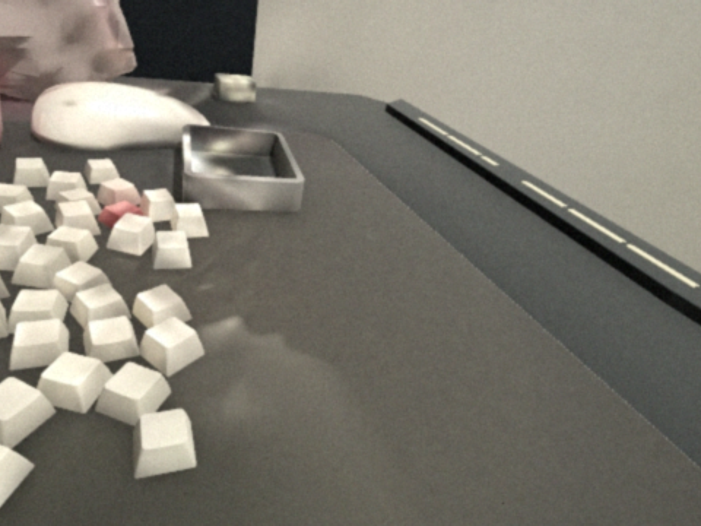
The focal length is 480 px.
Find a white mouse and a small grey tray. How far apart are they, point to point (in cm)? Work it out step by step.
White mouse: pixel (121, 108), depth ≈ 34.2 cm
Small grey tray: pixel (234, 154), depth ≈ 37.4 cm
Difference across the image ≈ 7.7 cm
Depth difference = 37.4 − 34.2 = 3.2 cm
Straight-line distance = √(difference across the image² + depth difference²) = √(7.7² + 3.2²) = 8.3 cm
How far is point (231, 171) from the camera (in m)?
0.345
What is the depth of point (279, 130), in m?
0.460
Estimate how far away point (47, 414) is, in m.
0.158
